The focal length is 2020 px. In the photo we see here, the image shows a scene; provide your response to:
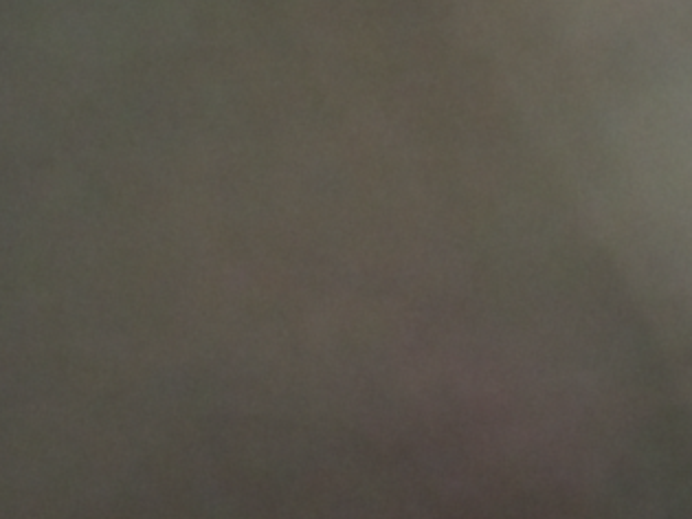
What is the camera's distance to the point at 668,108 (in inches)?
5.95

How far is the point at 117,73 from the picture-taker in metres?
0.147

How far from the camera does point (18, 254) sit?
15.5 centimetres

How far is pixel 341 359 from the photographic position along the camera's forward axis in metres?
0.161

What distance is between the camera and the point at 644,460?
0.554 ft

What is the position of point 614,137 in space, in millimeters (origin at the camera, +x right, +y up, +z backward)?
(20, 9, -152)

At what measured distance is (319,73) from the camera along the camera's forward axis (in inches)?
5.82

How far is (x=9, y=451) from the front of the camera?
0.539ft

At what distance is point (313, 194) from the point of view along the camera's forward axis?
0.503 ft

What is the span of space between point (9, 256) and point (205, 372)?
0.060ft

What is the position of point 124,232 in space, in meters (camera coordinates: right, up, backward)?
(-0.017, 0.002, -0.154)

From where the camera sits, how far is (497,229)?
15.6cm

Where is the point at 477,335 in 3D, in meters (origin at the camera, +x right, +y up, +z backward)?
(0.011, -0.006, -0.161)
